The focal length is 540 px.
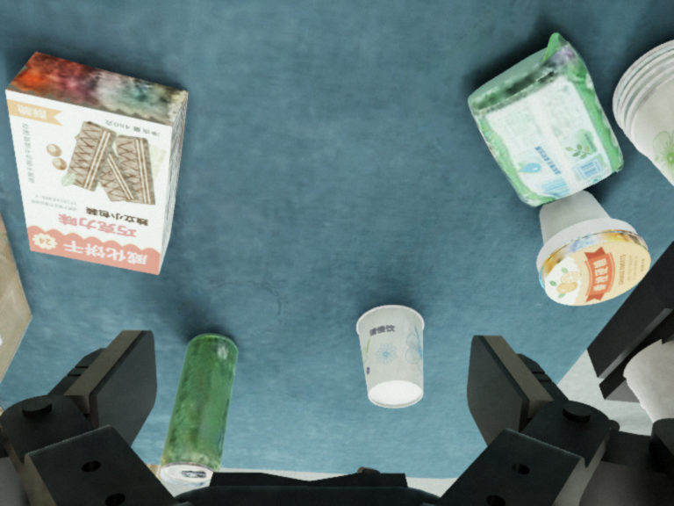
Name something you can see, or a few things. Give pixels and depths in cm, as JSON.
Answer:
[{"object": "green wet wipes pack", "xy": [546, 124], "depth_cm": 35.9}, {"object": "green drink can", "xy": [197, 418], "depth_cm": 51.9}, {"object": "orange candy tub", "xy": [593, 227], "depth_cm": 39.4}]

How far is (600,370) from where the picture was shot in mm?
658

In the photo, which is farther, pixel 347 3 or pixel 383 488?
pixel 347 3

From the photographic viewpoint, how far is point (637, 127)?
355mm

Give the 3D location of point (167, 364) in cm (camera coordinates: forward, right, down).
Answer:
(63.7, -20.0, 13.1)

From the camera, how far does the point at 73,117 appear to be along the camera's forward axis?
0.342 m

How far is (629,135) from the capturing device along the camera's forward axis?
37.3 cm

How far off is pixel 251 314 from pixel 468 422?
363mm

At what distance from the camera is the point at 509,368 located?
124mm

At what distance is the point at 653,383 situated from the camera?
0.578 meters

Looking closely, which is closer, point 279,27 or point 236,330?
point 279,27

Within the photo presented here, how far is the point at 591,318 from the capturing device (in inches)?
22.52

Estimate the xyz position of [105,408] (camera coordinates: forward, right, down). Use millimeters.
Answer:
(112, -48, 32)

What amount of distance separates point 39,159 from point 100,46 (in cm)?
8.6

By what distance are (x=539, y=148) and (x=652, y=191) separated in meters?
0.143

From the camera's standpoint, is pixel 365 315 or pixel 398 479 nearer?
pixel 398 479

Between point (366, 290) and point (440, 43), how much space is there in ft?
0.840

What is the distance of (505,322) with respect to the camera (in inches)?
22.75
